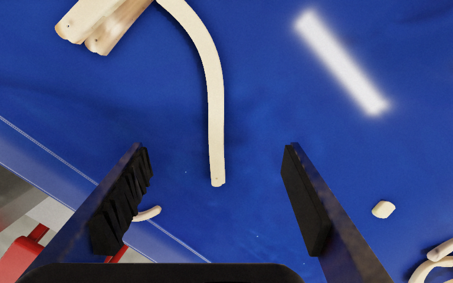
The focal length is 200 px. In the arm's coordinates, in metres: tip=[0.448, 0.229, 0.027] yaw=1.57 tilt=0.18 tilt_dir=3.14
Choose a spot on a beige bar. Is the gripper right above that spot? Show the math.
Beige bar: at (107, 38)
Spot straight below the gripper: (218, 139)
Offset right in the image ≈ -0.063 m
Offset up in the image ≈ 0.061 m
Image right, in the arm's axes = (cos(yaw), sin(yaw)) = (cos(1.57), sin(1.57)) = (0.001, 1.000)
Image up, in the arm's axes = (-sin(yaw), cos(yaw)) = (-1.000, 0.001)
Move = offset right * image right + offset up * image up = -0.063 * (0.001, 1.000) + 0.061 * (-1.000, 0.001) = (-0.061, -0.063) m
Goal = tip + move = (0.448, 0.229) + (-0.061, -0.063) = (0.387, 0.166) m
Distance to move = sqrt((-0.061)^2 + (-0.063)^2) = 0.088 m
Lined up (within 0.02 m)? 0.088 >= 0.02, so no
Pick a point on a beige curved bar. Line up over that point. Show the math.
Beige curved bar: at (214, 89)
Spot straight below the gripper: (218, 139)
Offset right in the image ≈ -0.001 m
Offset up in the image ≈ 0.033 m
Image right, in the arm's axes = (cos(yaw), sin(yaw)) = (cos(1.57), sin(1.57)) = (0.001, 1.000)
Image up, in the arm's axes = (-sin(yaw), cos(yaw)) = (-1.000, 0.001)
Move = offset right * image right + offset up * image up = -0.001 * (0.001, 1.000) + 0.033 * (-1.000, 0.001) = (-0.033, -0.001) m
Goal = tip + move = (0.448, 0.229) + (-0.033, -0.001) = (0.415, 0.228) m
Distance to move = sqrt((-0.033)^2 + (-0.001)^2) = 0.033 m
Lined up before the move (within 0.02 m)? 0.033 >= 0.02, so no
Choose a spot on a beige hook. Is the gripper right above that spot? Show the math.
Beige hook: at (443, 251)
Spot straight below the gripper: (218, 139)
Offset right in the image ≈ 0.195 m
Offset up in the image ≈ -0.105 m
Image right, in the arm's axes = (cos(yaw), sin(yaw)) = (cos(1.57), sin(1.57)) = (0.001, 1.000)
Image up, in the arm's axes = (-sin(yaw), cos(yaw)) = (-1.000, 0.001)
Move = offset right * image right + offset up * image up = 0.195 * (0.001, 1.000) + (-0.105) * (-1.000, 0.001) = (0.105, 0.195) m
Goal = tip + move = (0.448, 0.229) + (0.105, 0.195) = (0.553, 0.424) m
Distance to move = sqrt(0.105^2 + 0.195^2) = 0.221 m
Lined up (within 0.02 m)? 0.221 >= 0.02, so no
